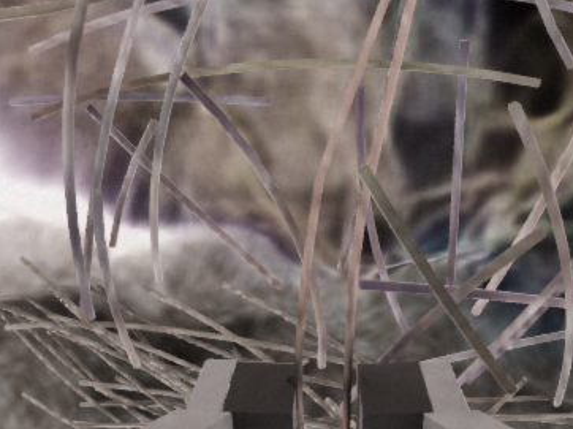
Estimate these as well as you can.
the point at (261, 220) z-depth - 5.5 inches.
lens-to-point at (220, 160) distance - 5.3 inches.
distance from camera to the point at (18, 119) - 5.1 inches.
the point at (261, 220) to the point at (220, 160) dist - 0.7 inches.
